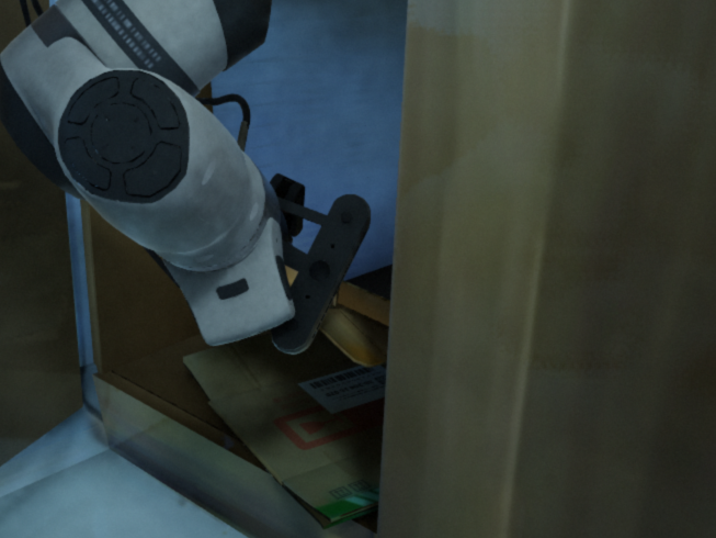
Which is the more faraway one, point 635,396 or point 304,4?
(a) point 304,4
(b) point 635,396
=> a
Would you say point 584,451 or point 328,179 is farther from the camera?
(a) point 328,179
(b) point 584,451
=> a
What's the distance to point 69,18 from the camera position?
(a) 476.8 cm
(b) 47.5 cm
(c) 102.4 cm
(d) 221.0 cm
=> b
